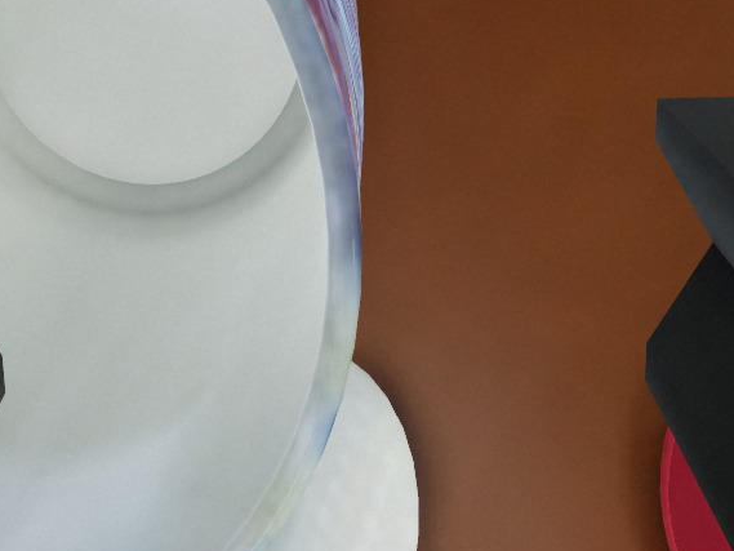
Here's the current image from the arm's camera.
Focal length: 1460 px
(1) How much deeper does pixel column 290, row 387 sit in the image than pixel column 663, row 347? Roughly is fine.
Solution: 1 inch
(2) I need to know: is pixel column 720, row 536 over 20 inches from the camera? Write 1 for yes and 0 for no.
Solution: 0
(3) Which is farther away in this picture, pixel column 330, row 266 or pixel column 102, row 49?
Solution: pixel column 102, row 49
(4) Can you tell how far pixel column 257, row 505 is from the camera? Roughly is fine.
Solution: 5 inches
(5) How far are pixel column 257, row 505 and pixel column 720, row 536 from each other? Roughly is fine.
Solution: 5 inches
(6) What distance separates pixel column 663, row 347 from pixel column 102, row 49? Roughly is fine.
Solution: 5 inches
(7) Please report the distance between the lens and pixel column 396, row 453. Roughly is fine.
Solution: 9 inches
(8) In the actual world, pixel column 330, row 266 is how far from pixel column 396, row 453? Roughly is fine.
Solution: 5 inches
